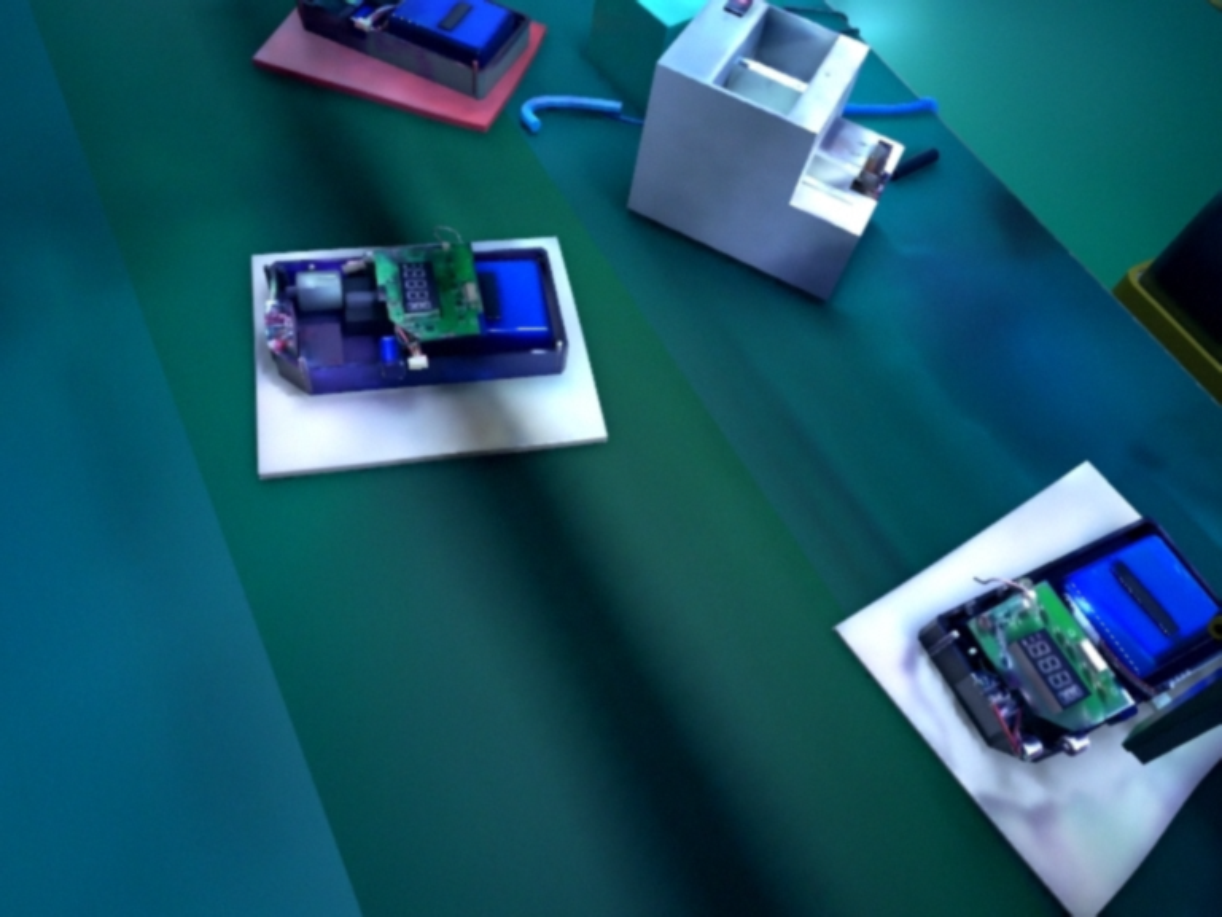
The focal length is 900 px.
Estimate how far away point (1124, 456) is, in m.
0.70
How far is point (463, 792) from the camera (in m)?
0.51
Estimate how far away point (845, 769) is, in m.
0.54
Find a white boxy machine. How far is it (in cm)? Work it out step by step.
Pixel: (802, 185)
Edge pixels: (652, 82), (882, 189)
Apparent span = √((882 − 652)² + (189 − 82)²) = 254 px
True span ≈ 19.7 cm
Distance from the camera = focal length × true span ÷ apparent span = 900 × 19.7 ÷ 254 = 69.8 cm
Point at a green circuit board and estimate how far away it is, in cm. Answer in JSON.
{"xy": [1058, 656], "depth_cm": 53.8}
